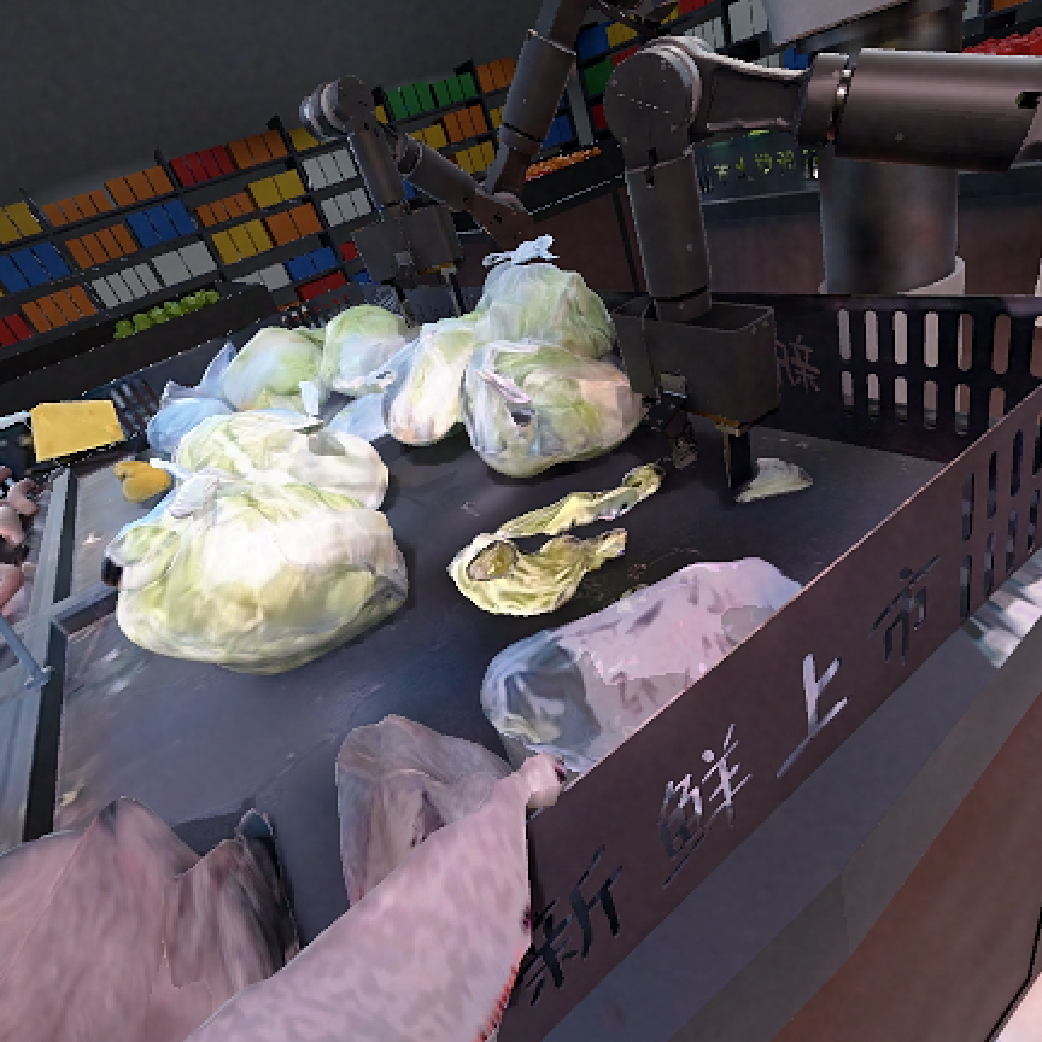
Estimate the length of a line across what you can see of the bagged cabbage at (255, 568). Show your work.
Physical span ≈ 16.5 cm
Opposite edges: (238, 672), (271, 482)
Apparent span = √((271 − 238)² + (672 − 482)²) = 193 px
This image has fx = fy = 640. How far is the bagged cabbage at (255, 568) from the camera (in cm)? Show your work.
Distance = focal length × physical span ÷ apparent span = 640 × 16.5 ÷ 193 = 54.7 cm
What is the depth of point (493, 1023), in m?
0.20
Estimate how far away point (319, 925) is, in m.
0.38
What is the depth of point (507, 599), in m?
0.57
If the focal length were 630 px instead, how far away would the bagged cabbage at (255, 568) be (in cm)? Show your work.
Distance = focal length × physical span ÷ apparent span = 630 × 16.5 ÷ 193 = 53.9 cm
